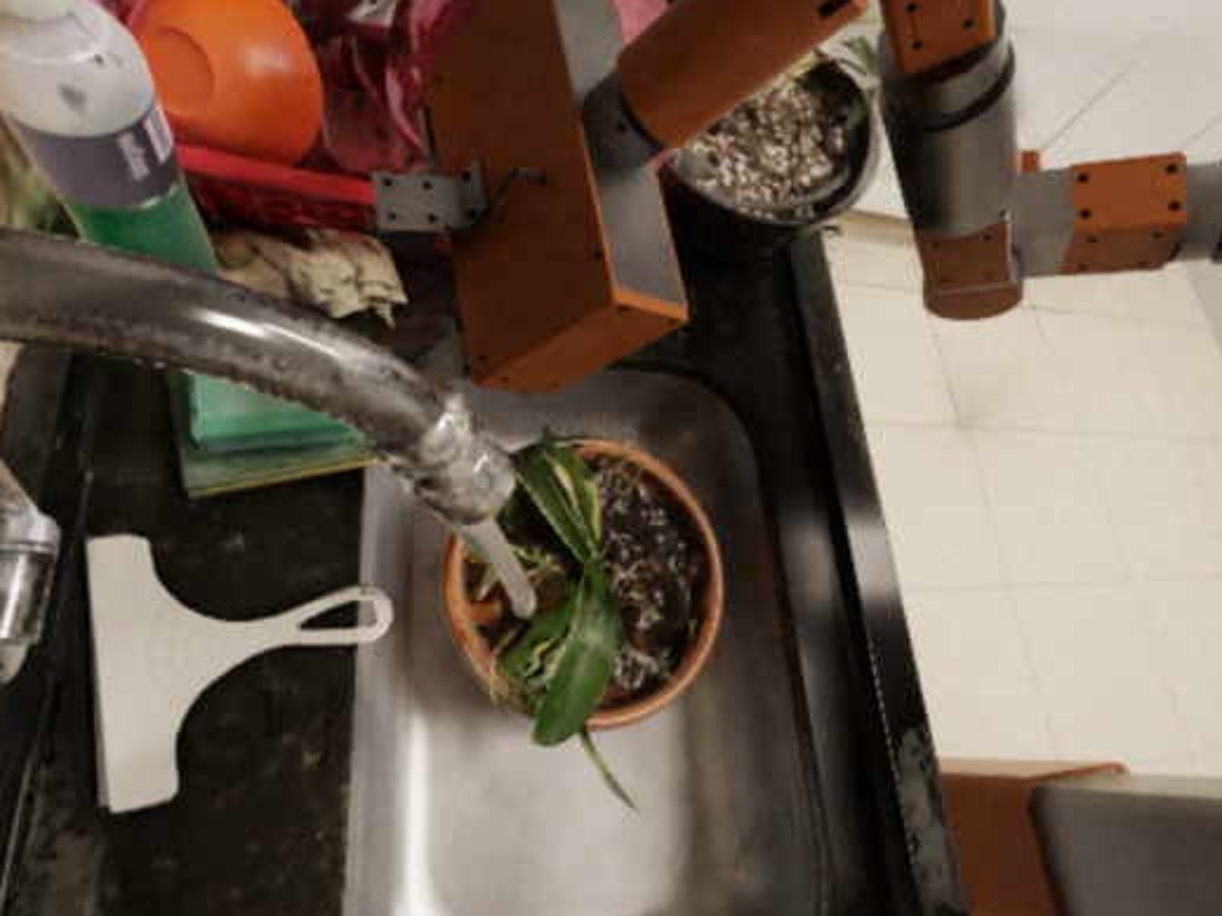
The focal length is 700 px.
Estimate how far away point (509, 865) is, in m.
0.536
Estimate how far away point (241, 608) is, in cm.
42.5
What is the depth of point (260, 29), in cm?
41.2
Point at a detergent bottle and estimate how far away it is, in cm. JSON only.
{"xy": [62, 67], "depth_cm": 28.5}
